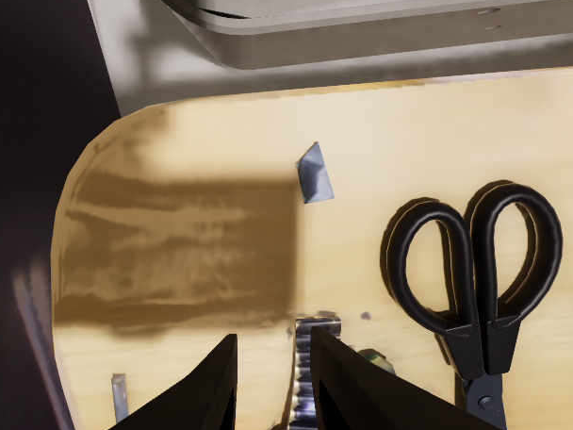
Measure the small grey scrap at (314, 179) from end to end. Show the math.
True span ≈ 2.0 cm
Opposite edges: (309, 150), (319, 201)
Apparent span = √((319 − 309)² + (201 − 150)²) = 52 px
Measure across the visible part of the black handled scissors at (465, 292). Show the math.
True span ≈ 6.2 cm
Opposite edges: (386, 266), (530, 313)
Apparent span = √((530 − 386)² + (313 − 266)²) = 151 px
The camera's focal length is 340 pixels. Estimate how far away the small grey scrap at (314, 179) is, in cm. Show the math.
Depth = focal length × true span / apparent span = 340 × 2.0 / 52 = 13.1 cm
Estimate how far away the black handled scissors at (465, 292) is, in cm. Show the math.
Depth = focal length × true span / apparent span = 340 × 6.2 / 151 = 14.0 cm
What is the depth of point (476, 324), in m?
0.134
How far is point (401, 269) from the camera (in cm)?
12.7
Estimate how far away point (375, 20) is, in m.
0.152
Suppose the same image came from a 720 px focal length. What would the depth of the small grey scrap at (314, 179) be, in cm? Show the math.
Depth = focal length × true span / apparent span = 720 × 2.0 / 52 = 27.7 cm
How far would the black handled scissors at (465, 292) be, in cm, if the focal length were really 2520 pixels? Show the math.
Depth = focal length × true span / apparent span = 2520 × 6.2 / 151 = 103.5 cm
